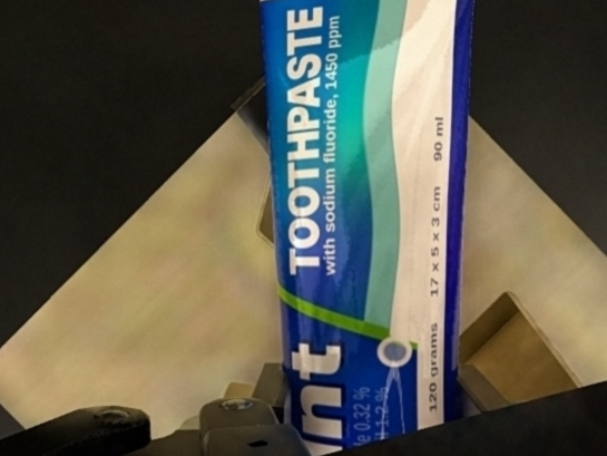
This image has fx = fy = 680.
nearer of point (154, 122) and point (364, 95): Point (364, 95)
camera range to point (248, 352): 18 cm
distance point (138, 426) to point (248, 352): 8 cm
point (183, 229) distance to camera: 18 cm
